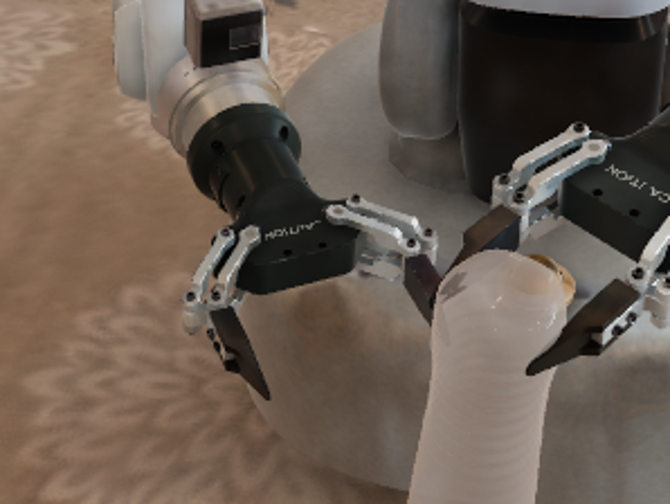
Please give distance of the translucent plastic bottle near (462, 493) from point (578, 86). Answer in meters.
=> 0.49 m
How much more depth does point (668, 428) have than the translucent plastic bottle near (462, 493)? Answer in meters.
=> 0.47 m
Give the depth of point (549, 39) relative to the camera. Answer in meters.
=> 1.10 m
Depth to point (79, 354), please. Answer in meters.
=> 1.54 m
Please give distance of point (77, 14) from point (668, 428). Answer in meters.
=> 1.24 m
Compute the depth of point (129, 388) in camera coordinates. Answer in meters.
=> 1.50 m
